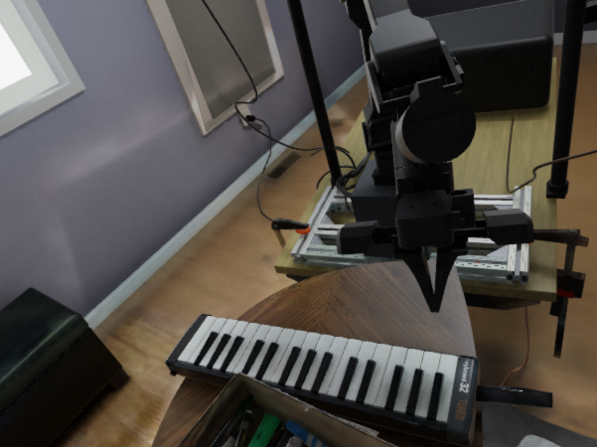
Would you say the point at (474, 173) or the point at (564, 391) is farther from the camera? Reply in plain English. The point at (564, 391) sits farther back.
In this picture, how far from the camera is the point at (30, 416)? Reply in plain English. The camera is 158.1 cm from the point at (30, 416).
The point at (547, 0) is less than 280 cm from camera, true? (Y/N) Y
How far are the point at (564, 391) and the point at (343, 381) from each other? Reply in plain English. About 127.1 cm, straight-line.
